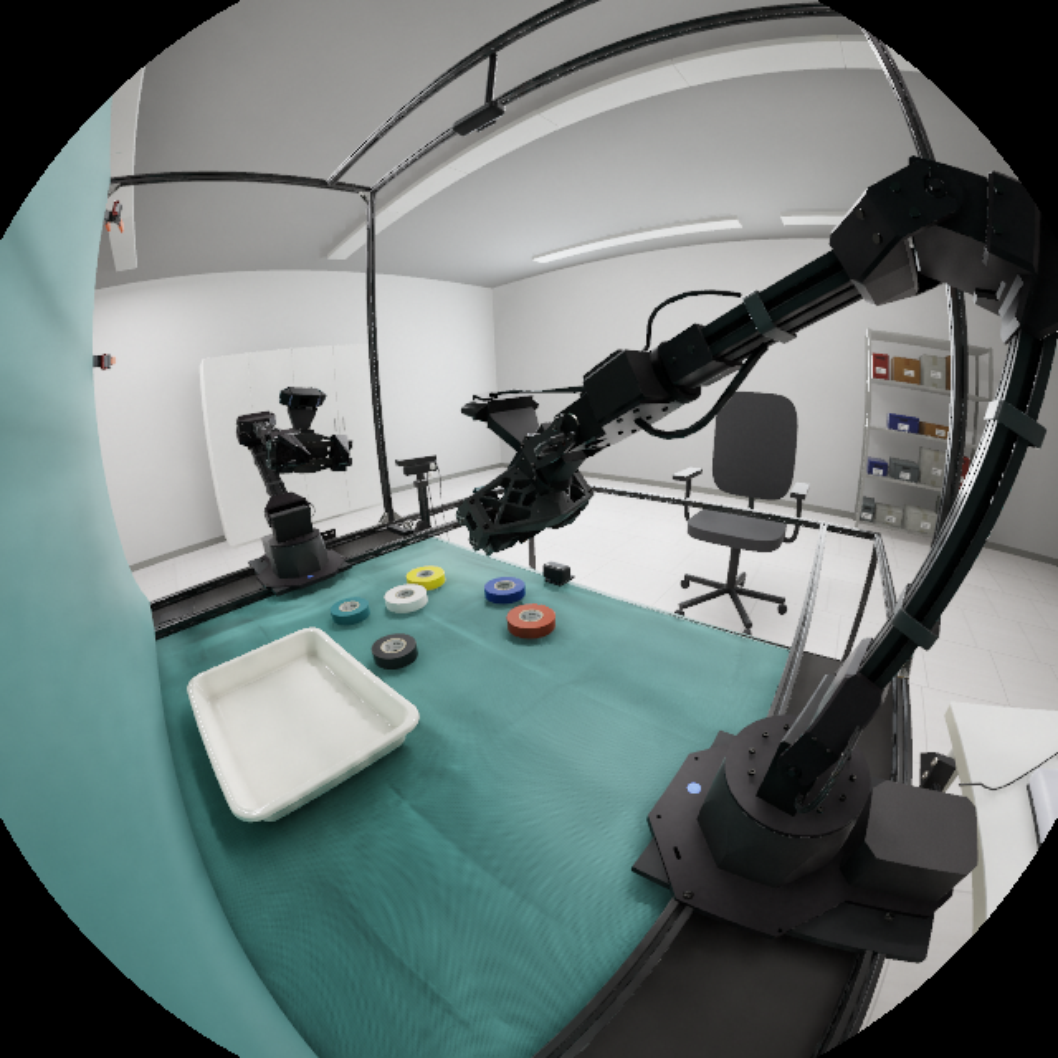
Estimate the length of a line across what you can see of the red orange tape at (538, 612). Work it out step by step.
True span ≈ 7.1 cm
Opposite edges: (507, 620), (555, 620)
Span in pixels = 555 − 507 = 48 px
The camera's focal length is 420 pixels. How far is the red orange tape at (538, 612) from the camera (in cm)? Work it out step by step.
Depth = focal length × true span ÷ span in pixels = 420 × 7.1 ÷ 48 = 62.1 cm
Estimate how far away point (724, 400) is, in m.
0.23
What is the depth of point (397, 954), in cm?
17.6
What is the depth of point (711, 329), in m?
0.21
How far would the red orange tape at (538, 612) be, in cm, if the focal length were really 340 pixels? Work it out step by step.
Depth = focal length × true span ÷ span in pixels = 340 × 7.1 ÷ 48 = 50.3 cm
